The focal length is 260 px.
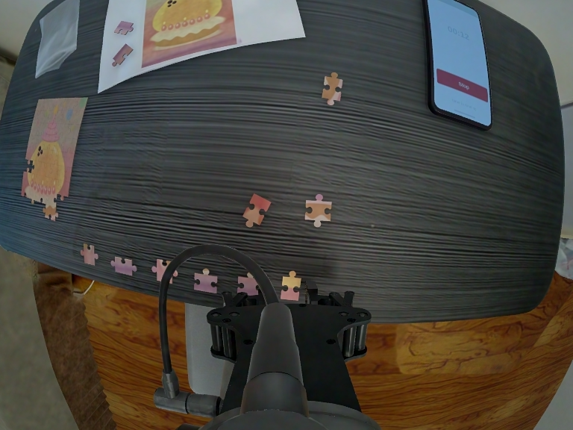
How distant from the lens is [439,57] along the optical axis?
192mm

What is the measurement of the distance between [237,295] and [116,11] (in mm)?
334

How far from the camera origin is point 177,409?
72mm

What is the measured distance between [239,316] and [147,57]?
0.24 m

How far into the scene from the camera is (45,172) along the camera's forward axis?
8.28 inches

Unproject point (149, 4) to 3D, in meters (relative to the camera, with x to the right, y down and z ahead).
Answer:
(-0.150, -0.230, 0.197)

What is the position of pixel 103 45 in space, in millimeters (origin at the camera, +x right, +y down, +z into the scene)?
(-203, -188, 200)

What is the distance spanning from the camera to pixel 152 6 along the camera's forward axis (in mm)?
197

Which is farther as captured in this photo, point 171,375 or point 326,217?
point 326,217

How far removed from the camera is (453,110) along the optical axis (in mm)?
196

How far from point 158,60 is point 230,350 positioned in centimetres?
24.9

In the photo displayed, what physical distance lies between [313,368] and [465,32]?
327 mm

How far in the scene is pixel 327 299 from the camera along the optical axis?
17.5 centimetres

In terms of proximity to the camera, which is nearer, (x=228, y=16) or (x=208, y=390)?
(x=228, y=16)

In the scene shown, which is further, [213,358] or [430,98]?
[213,358]

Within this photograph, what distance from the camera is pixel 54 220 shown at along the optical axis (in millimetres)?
214

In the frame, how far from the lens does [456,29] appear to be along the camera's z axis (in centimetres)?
18.9
